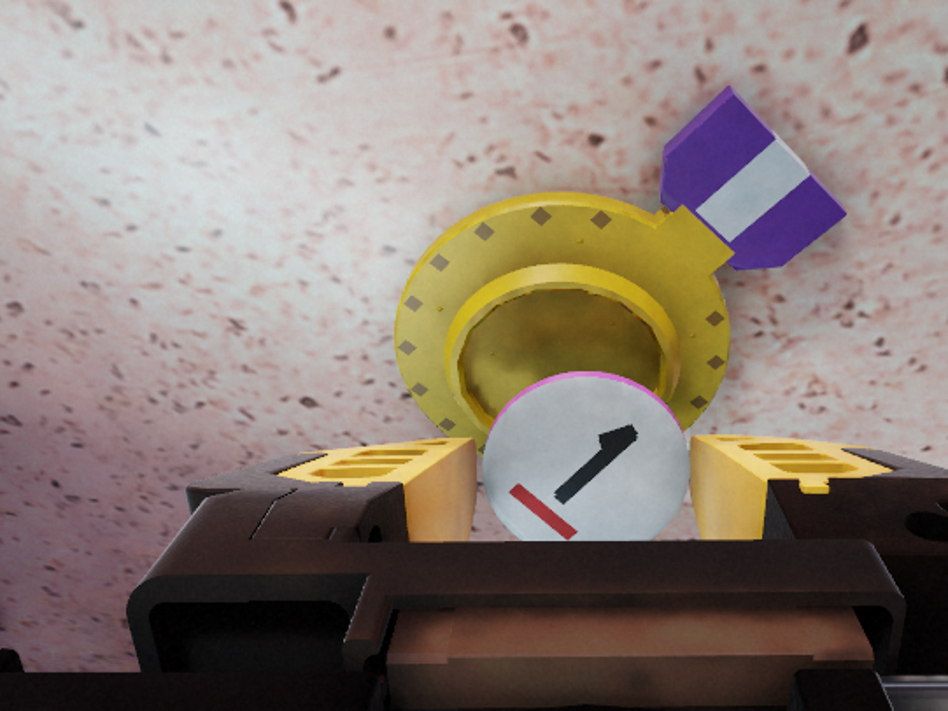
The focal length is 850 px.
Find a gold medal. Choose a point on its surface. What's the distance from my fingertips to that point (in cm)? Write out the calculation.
Where the fingertips would meet: pixel (586, 462), depth ≈ 16.7 cm
Gold medal: pixel (523, 274), depth ≈ 16.4 cm
Forward = object depth - fingertip depth = 16.4 - 16.7 = -0.3 cm
Right of the fingertips ≈ -1.2 cm
Down from the fingertips ≈ -3.7 cm
Total distance = √(forward² + right² + down²) = √((-0.3)² + (-1.2)² + (-3.7)²) = 3.9 cm
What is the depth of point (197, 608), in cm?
8.1
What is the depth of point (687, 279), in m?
0.171
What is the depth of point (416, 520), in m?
0.110
